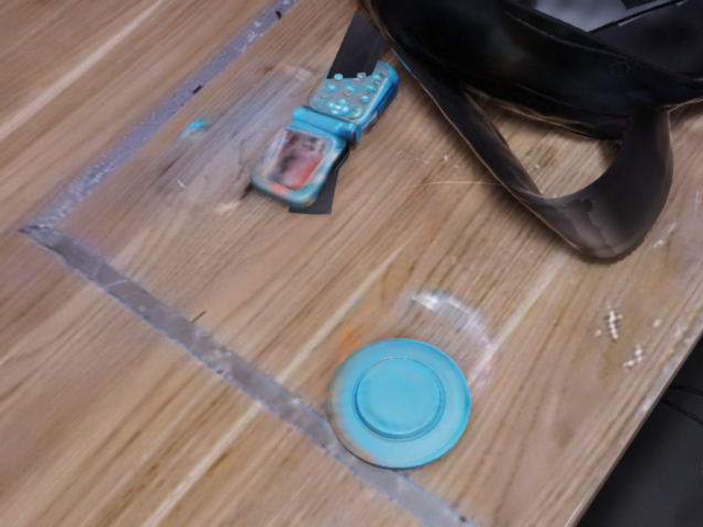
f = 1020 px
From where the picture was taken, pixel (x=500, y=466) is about 67.5 cm away.
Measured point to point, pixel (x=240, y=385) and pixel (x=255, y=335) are 4.2 cm apart.
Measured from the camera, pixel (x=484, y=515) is 65.6 cm away.
